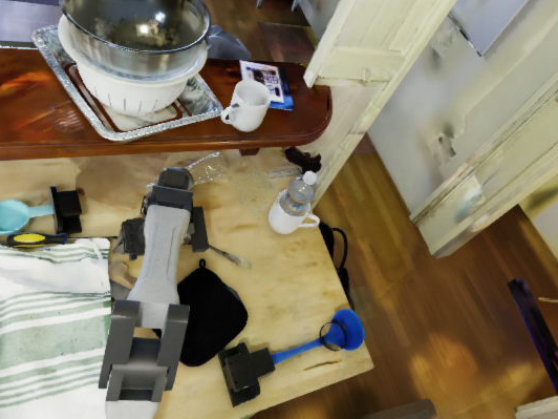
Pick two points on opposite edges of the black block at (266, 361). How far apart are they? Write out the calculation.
Real size ≈ 21.3 cm
Edge pixels: (225, 380), (319, 339)
Apparent size = √((319 − 225)² + (380 − 339)²) = 103 px
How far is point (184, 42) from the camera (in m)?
0.919
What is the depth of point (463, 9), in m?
2.142
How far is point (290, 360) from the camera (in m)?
0.890
